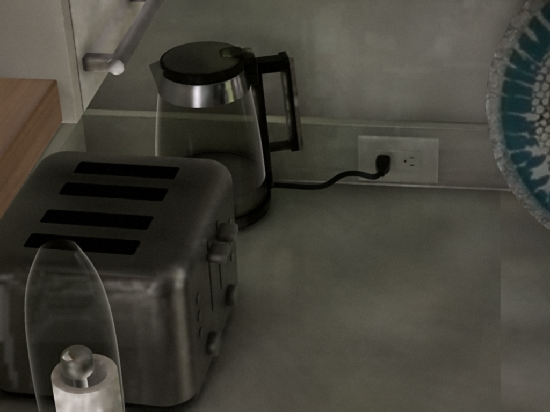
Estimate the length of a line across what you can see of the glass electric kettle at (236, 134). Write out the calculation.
Physical size ≈ 22.0 cm
Endpoints: (155, 140), (301, 130)
Size in the image = √((301 - 155)² + (140 - 130)²) = 146 px
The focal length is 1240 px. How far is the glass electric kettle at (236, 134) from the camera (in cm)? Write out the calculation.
Distance from the camera = focal length × physical size / size in the image = 1240 × 22.0 / 146 = 186.8 cm
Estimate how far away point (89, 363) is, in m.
1.07
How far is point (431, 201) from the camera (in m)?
1.89
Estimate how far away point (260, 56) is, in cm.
188.3
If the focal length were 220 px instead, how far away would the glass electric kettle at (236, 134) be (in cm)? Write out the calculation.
Distance from the camera = focal length × physical size / size in the image = 220 × 22.0 / 146 = 33.2 cm
